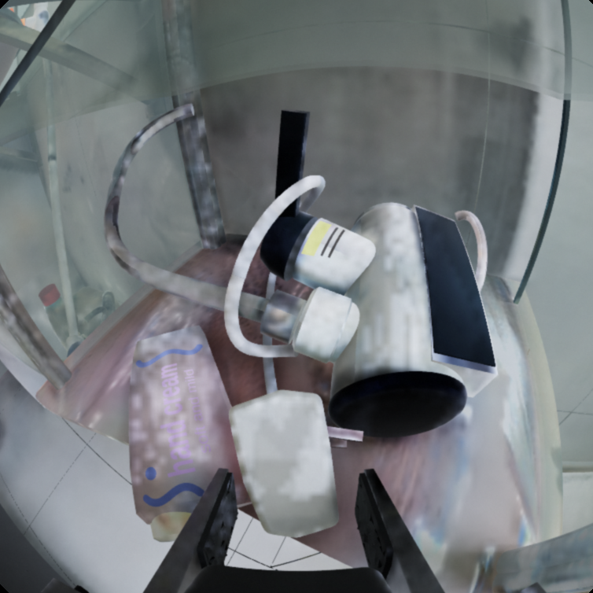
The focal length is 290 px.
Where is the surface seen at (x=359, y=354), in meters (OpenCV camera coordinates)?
(0.026, 0.024, 0.113)

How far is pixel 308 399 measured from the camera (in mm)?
113

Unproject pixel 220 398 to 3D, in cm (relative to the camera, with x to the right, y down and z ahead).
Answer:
(-4.1, 5.5, 14.5)

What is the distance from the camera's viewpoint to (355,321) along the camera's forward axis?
4.95 inches

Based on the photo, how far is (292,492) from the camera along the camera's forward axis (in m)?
0.09

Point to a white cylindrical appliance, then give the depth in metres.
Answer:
[403,284], 0.126 metres

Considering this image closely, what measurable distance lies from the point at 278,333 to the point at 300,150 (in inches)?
3.54

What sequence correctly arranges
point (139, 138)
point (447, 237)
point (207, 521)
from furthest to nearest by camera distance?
point (139, 138) > point (447, 237) > point (207, 521)

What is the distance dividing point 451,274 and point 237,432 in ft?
0.41

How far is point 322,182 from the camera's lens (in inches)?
5.90

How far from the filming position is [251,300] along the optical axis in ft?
0.47

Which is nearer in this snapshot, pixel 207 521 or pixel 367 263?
pixel 207 521

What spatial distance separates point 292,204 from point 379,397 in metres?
0.11

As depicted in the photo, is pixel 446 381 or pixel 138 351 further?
pixel 138 351

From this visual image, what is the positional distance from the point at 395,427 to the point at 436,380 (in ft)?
0.14

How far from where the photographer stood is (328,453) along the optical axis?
10.4cm

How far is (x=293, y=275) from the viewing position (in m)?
0.17

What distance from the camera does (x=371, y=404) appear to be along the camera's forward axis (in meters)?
0.11
